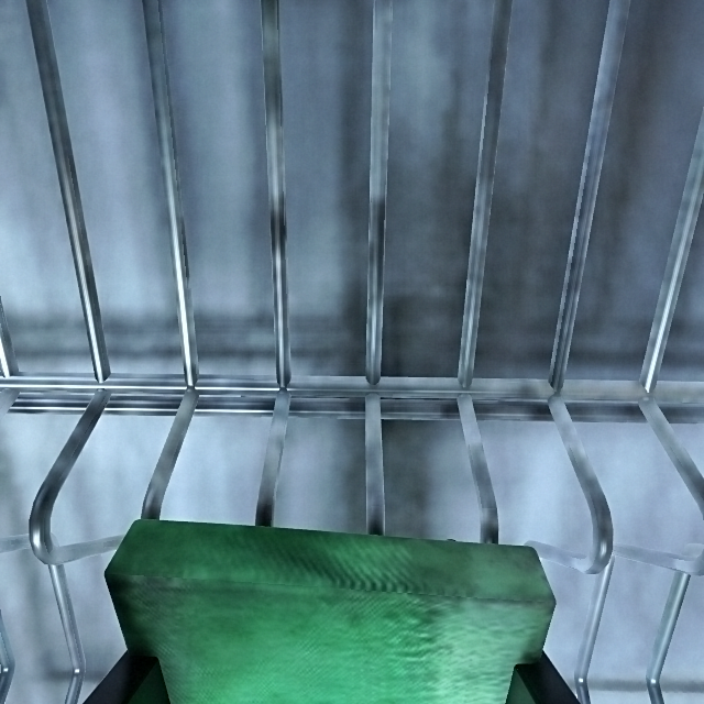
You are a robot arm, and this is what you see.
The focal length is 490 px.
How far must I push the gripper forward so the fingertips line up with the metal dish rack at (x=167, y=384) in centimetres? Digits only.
1.6
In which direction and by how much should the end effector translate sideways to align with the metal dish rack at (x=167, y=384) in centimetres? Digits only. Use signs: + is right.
-4.4
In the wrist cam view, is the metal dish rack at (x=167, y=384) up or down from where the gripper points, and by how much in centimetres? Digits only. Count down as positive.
-6.1
